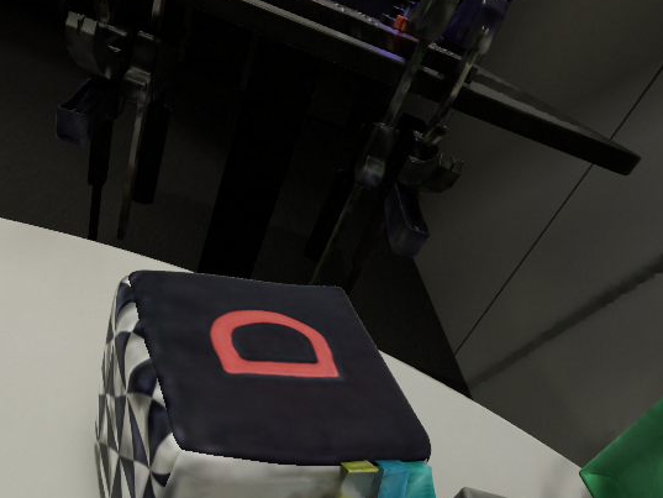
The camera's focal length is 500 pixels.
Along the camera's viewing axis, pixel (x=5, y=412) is 17.1 cm out.
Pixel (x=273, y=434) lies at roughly 11.2 cm from the camera.
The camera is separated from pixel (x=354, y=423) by 12.8 cm.
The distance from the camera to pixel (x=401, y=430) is 13.3 cm.
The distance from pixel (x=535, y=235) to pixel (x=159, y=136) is 151.9 cm.
